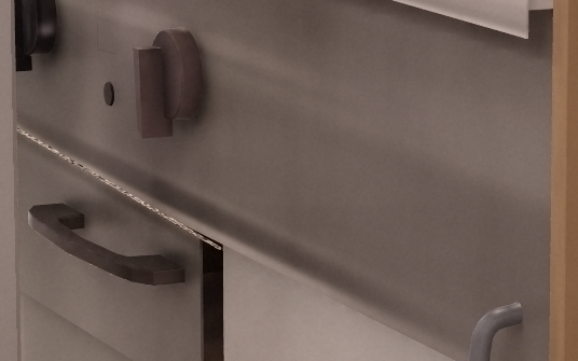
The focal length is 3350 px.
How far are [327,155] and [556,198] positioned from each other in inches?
8.03

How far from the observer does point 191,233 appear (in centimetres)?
152.4

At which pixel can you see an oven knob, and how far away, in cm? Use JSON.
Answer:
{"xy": [156, 98], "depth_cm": 151.9}

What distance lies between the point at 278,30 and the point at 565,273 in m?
0.264

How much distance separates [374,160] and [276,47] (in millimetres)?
104

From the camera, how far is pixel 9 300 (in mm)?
1251

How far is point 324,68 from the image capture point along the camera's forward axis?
1377mm

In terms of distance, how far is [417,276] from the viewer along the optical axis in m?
1.309

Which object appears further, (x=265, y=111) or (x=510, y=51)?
(x=265, y=111)

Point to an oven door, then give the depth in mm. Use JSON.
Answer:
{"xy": [72, 227], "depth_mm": 1654}

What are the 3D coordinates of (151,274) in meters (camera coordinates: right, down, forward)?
(-0.063, 0.043, 1.531)

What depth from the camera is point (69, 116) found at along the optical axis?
5.477 ft

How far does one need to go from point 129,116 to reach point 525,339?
16.01 inches

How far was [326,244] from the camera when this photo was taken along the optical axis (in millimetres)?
1389

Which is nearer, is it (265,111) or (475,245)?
(475,245)

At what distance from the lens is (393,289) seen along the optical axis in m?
1.332

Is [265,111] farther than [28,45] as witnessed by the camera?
No

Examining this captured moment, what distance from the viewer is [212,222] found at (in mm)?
1504

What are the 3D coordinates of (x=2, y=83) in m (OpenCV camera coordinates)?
(-0.106, -0.036, 1.235)
